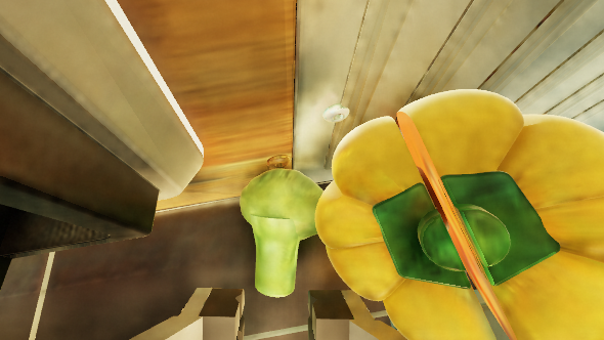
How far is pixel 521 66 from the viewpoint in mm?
64

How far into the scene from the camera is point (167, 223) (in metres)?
0.100

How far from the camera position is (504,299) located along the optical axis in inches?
1.68

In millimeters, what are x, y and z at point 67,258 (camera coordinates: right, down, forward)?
(-95, 36, 92)

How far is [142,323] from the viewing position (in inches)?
3.37

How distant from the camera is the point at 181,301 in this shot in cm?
8.9

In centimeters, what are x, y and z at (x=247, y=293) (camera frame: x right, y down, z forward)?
(-2.1, 4.5, 9.2)

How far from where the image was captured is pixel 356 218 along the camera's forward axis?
0.156 ft

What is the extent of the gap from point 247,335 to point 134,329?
4.0 cm

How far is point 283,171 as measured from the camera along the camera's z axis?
0.083 metres

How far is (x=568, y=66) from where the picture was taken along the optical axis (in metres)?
0.069

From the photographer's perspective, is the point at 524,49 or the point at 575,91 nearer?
the point at 524,49

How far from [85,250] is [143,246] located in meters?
0.024

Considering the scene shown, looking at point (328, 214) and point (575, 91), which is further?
point (575, 91)

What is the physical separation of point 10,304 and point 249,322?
9.1cm

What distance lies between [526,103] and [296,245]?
0.081 m

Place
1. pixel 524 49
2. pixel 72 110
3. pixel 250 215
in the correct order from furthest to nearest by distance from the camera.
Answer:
pixel 250 215
pixel 524 49
pixel 72 110
